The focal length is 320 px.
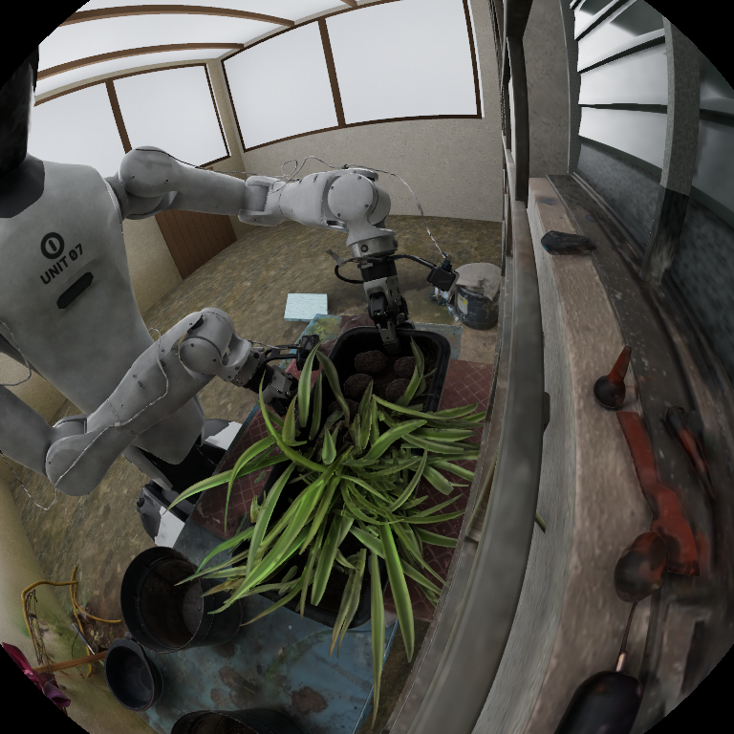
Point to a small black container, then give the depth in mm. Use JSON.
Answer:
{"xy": [130, 636], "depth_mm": 273}

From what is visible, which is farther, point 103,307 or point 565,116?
point 565,116

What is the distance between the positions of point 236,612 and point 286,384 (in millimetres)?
412

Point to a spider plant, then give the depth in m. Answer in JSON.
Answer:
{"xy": [286, 475], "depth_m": 0.367}

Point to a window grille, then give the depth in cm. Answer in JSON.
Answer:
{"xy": [462, 653], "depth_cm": 3.2}

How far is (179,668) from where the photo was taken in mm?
286

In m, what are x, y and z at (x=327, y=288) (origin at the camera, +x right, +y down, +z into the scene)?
(-0.316, -0.628, 2.458)

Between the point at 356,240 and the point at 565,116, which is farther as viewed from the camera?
the point at 565,116

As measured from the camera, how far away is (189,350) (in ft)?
1.443

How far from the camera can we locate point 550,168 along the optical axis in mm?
715

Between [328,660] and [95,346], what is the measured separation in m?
0.591

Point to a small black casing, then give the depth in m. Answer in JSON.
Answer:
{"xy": [562, 247], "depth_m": 0.373}

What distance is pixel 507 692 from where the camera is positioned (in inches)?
4.79

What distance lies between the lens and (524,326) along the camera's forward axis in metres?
0.080

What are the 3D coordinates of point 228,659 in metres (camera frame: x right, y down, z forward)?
(-0.217, 0.460, 0.311)

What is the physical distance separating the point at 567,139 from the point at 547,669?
110.0 centimetres

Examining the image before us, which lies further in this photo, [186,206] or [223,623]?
[186,206]

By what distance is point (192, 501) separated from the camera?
0.881 meters

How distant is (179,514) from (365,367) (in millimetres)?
911

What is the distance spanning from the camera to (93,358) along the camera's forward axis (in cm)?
37.3

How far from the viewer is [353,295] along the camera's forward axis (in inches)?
91.35
